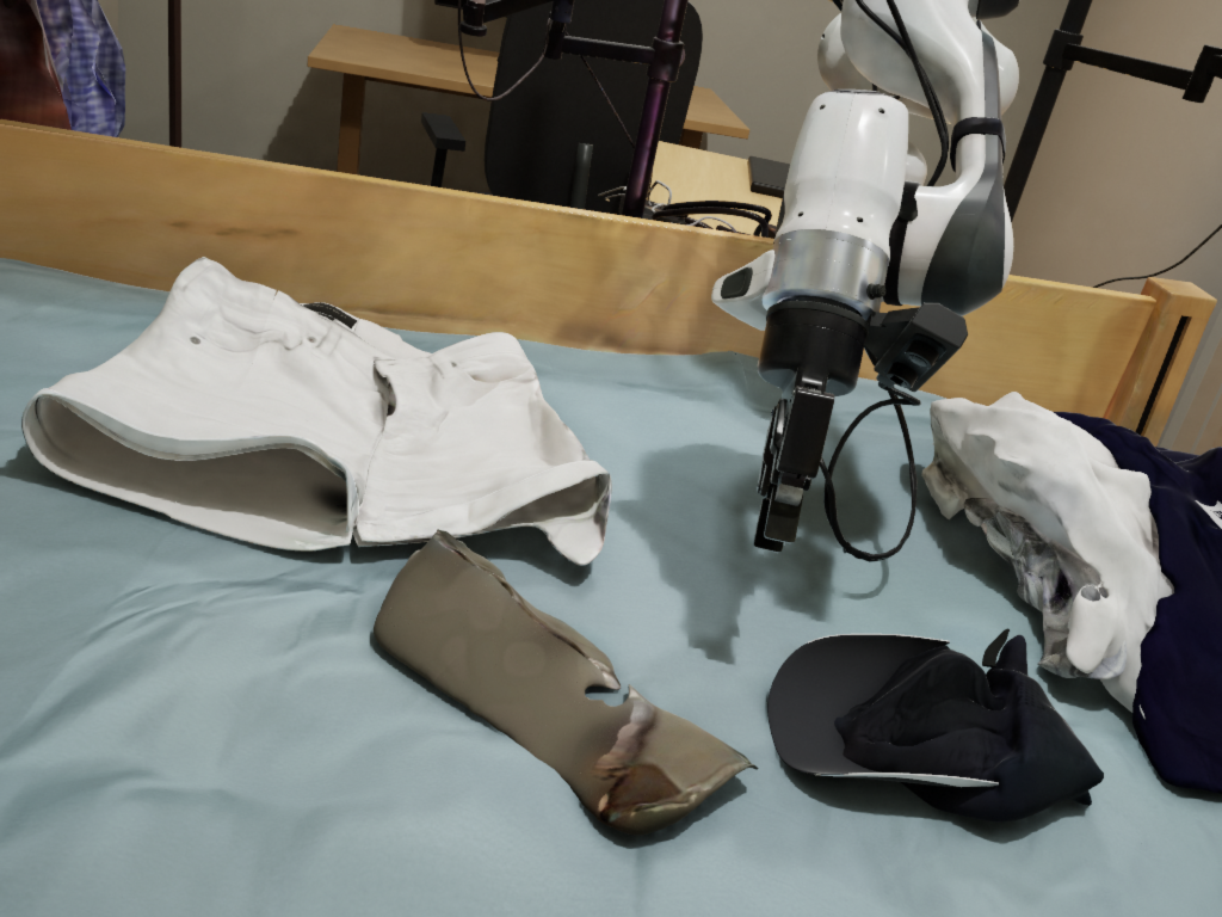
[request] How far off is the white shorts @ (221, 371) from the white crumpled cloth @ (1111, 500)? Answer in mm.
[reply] 791 millimetres.
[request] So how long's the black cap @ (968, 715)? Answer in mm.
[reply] 199 millimetres.
